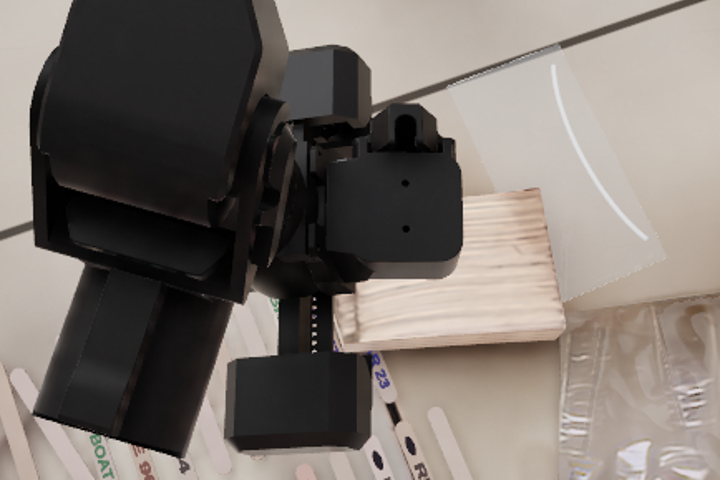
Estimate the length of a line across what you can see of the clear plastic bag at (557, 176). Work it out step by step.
Actual span ≈ 15.6 cm
Endpoints: (501, 65), (611, 282)
Span in pixels = √((611 − 501)² + (282 − 65)²) = 243 px
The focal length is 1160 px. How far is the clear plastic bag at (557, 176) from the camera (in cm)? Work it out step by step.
Distance from the camera = focal length × actual span / span in pixels = 1160 × 15.6 / 243 = 74.5 cm
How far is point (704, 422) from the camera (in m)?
0.683
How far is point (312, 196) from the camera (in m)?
0.481
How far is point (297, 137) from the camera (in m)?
0.543
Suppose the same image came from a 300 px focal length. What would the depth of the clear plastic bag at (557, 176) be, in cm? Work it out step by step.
Distance from the camera = focal length × actual span / span in pixels = 300 × 15.6 / 243 = 19.3 cm
